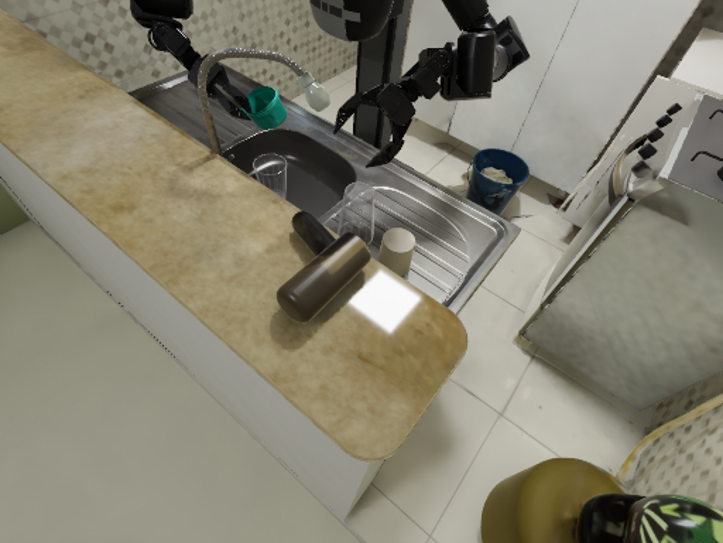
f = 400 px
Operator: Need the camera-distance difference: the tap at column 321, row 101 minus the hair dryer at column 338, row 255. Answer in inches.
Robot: About 3.9 inches further away.
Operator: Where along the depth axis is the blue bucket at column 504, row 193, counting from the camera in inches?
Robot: Around 81.3 inches.
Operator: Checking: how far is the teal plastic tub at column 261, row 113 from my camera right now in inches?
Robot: 39.3 inches or so.
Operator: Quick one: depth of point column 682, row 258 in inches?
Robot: Close to 43.7 inches.
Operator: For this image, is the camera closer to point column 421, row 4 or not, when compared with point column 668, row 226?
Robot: no
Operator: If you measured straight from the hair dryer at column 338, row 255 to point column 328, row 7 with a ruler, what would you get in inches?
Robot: Around 36.6 inches.
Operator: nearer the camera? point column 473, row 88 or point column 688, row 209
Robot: I'd say point column 473, row 88.
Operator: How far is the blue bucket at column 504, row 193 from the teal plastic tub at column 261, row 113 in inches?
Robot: Around 57.6 inches, point to point.
